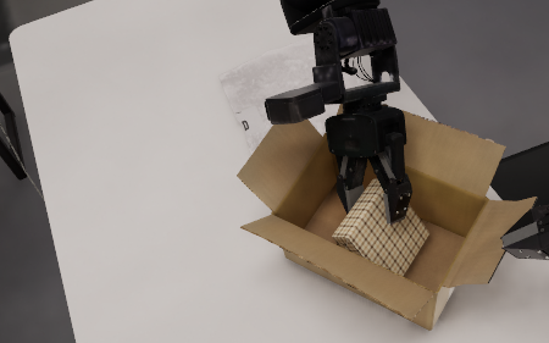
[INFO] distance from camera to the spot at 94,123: 104 cm.
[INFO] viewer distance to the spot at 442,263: 77 cm.
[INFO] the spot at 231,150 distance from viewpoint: 96 cm.
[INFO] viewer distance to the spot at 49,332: 171 cm.
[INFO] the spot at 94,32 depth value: 120 cm.
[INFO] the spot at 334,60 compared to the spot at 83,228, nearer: The spot at 334,60.
